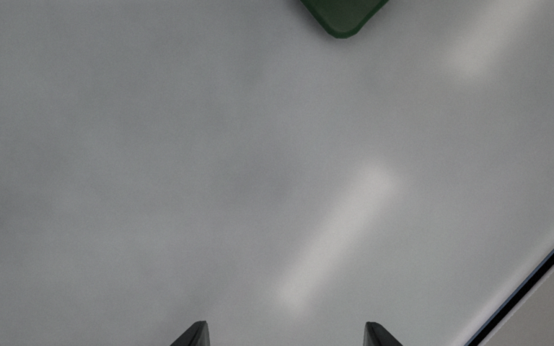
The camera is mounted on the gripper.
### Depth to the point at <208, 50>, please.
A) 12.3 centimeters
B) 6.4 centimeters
A) 12.3 centimeters

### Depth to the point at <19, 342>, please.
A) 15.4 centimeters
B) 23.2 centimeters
A) 15.4 centimeters

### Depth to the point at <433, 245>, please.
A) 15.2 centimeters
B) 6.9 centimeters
A) 15.2 centimeters

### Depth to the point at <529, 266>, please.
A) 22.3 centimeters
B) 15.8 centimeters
B) 15.8 centimeters

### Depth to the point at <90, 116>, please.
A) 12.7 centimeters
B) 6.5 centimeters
A) 12.7 centimeters

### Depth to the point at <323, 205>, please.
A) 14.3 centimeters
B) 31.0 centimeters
A) 14.3 centimeters

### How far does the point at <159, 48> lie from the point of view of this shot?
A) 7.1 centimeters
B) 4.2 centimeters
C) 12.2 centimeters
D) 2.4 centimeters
C) 12.2 centimeters

